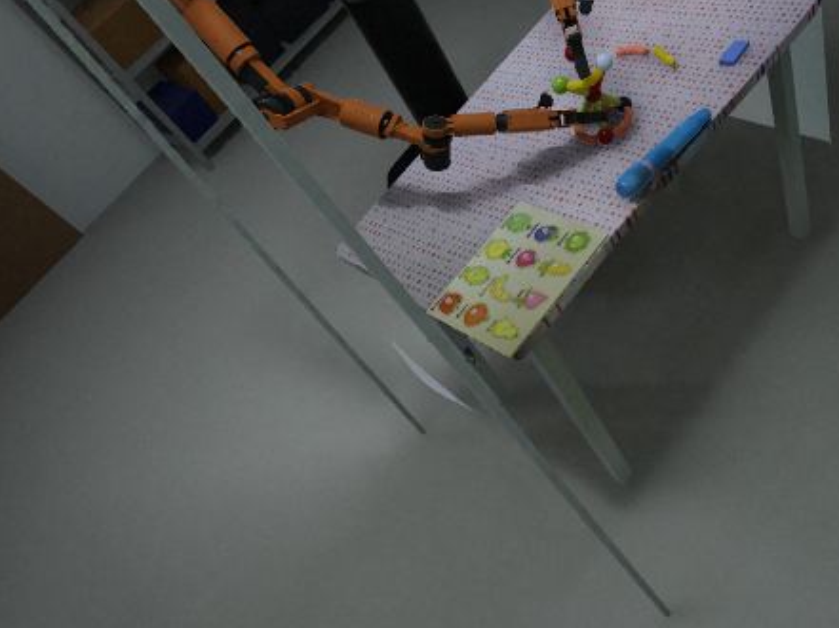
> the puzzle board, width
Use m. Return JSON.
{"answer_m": 0.30}
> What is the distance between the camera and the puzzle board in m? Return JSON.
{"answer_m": 1.37}
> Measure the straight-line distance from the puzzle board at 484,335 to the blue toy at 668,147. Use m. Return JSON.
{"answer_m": 0.49}
